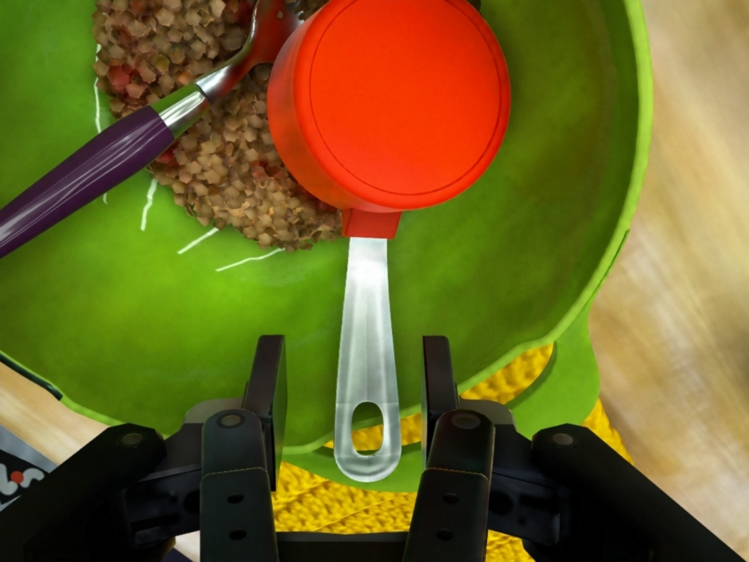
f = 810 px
1. Left or right of the claw is the loose lentils at (271, 191)? Tell me briefly.
Left, I think.
2. In 3D, how far are the fingertips from the spoon at (118, 146)? Answer in a sentence.
I'd put it at 0.085 meters.
3. Relative to the gripper, where exactly is point (348, 412): left/right, above/below, ahead/behind? Tell me briefly.
0.002 meters left, 0.021 meters down and 0.013 meters forward, gripper frame.
4. how far should the hand go to the side and up or down to be in front of point (339, 77)
Answer in a sentence.
Move the gripper 0.003 meters left and 0.072 meters up.
5. How far are the fingers' ends from point (741, 175)? Tell me briefly.
approx 0.163 meters
6. How far in the gripper's pointing direction does the loose lentils at (271, 191) lie beyond the fingertips? Tell me briefly.
About 0.072 meters, forward only.
